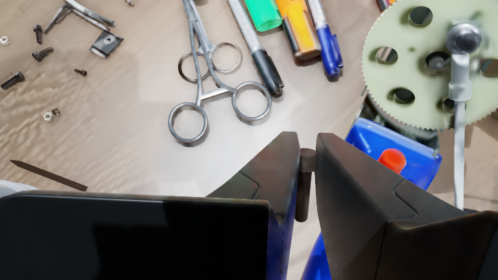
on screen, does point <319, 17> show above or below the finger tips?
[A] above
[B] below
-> A
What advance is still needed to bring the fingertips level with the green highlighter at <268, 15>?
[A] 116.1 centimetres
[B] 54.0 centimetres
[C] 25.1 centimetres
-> C
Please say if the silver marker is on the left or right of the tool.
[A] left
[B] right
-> A
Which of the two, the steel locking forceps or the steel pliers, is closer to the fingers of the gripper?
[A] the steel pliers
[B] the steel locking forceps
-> B
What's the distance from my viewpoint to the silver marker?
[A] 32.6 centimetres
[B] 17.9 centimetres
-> A
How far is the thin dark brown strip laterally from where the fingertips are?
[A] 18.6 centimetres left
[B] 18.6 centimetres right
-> A
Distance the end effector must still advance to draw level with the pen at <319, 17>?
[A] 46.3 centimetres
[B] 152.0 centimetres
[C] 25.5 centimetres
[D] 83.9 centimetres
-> C
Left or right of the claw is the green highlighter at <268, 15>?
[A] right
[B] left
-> B
